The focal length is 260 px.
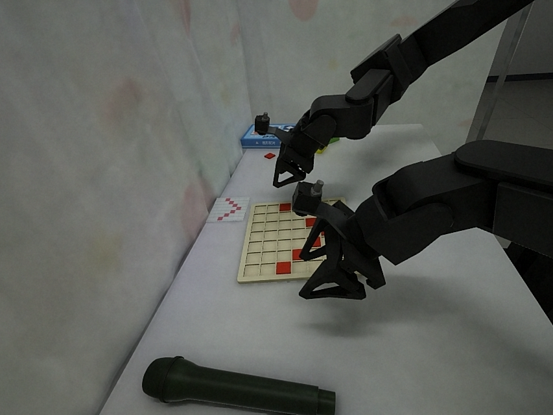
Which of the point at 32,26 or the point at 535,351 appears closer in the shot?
the point at 32,26

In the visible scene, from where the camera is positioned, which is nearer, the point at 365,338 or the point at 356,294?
the point at 356,294

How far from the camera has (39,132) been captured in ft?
0.927

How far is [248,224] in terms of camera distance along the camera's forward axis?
0.589m

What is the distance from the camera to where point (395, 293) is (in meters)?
0.416

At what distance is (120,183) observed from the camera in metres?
0.383

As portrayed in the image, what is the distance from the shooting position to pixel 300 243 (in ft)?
1.721

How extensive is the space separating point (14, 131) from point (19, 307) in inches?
6.51

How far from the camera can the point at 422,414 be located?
29.4 cm

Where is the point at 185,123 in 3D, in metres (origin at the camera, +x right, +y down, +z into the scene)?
(-0.194, -0.182, 0.594)

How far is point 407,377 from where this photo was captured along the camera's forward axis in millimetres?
324

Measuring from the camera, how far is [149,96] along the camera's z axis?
460 millimetres

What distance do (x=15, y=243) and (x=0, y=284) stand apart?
0.038 metres

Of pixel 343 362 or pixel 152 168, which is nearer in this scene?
pixel 343 362

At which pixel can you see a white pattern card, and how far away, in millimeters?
[222, 211], 648 millimeters

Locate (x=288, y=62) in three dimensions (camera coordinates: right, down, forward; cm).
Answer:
(5.1, -54.8, 100.0)

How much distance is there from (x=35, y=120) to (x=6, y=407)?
277 mm

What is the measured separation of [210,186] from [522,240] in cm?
60.9
